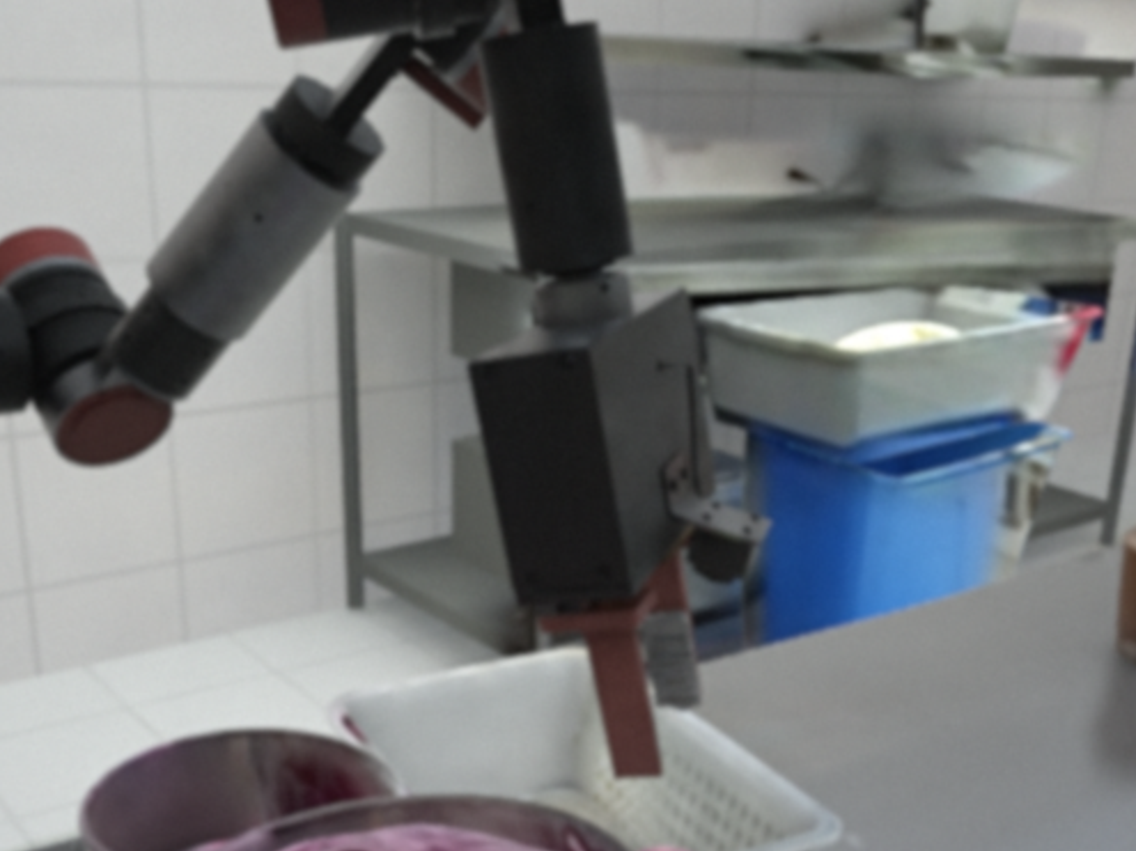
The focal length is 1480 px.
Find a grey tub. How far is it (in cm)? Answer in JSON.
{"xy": [802, 365], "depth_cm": 246.8}
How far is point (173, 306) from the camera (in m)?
0.820
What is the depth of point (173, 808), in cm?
64.2
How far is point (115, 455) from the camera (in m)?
0.904
